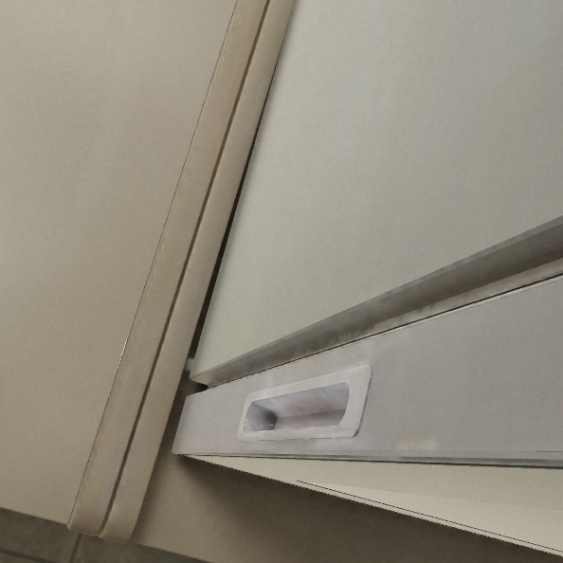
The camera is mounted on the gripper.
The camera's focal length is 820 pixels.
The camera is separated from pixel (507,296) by 18 cm.
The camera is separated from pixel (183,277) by 53 cm.
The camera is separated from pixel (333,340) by 31 cm.
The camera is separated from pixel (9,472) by 49 cm.
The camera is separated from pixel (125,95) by 57 cm.
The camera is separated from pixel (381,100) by 32 cm.
